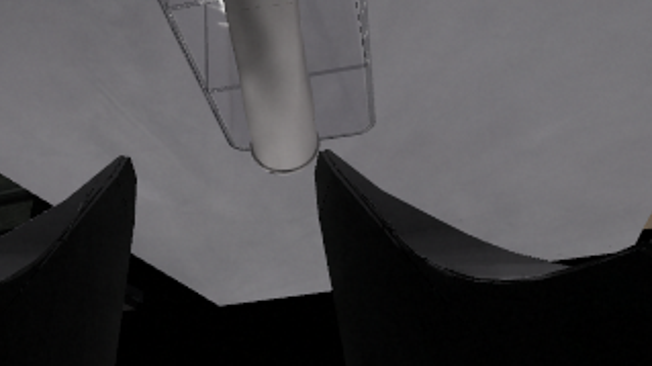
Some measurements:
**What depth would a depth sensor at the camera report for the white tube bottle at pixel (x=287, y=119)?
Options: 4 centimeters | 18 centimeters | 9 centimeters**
18 centimeters

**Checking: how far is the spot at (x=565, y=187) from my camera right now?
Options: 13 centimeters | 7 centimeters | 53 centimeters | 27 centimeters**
53 centimeters

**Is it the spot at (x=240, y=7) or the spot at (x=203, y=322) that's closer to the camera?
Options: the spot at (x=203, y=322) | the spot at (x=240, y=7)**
the spot at (x=240, y=7)

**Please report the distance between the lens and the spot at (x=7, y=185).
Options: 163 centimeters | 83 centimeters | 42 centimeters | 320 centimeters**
163 centimeters

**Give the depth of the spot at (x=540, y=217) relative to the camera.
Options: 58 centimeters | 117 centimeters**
58 centimeters

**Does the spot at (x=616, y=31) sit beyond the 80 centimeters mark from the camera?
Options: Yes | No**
No

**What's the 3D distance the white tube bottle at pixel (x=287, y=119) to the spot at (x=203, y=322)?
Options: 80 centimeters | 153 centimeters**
153 centimeters

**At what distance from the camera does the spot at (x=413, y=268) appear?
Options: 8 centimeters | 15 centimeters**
8 centimeters

